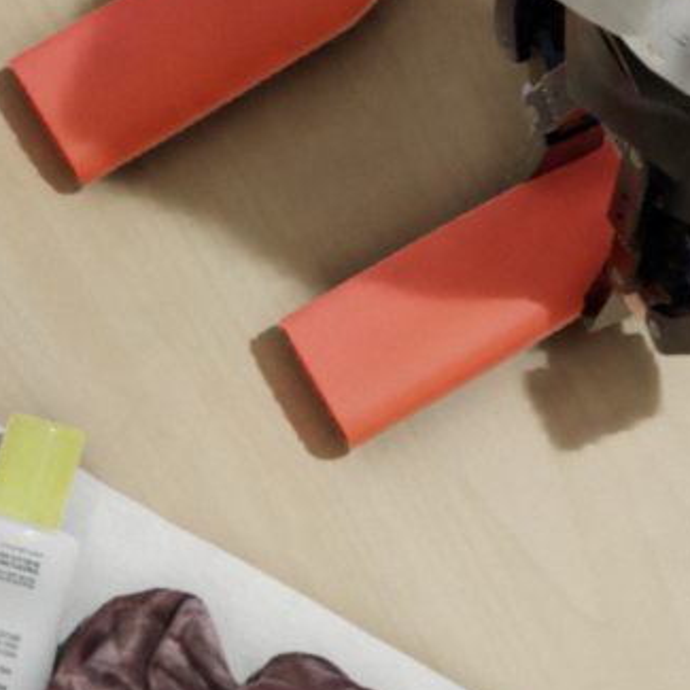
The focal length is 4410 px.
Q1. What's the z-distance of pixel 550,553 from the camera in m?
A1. 1.19

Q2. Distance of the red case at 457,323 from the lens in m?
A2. 1.18

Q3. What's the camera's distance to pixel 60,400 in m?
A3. 1.21

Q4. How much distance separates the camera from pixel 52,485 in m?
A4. 1.17

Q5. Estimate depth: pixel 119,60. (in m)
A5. 1.21

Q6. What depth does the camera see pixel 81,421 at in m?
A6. 1.21

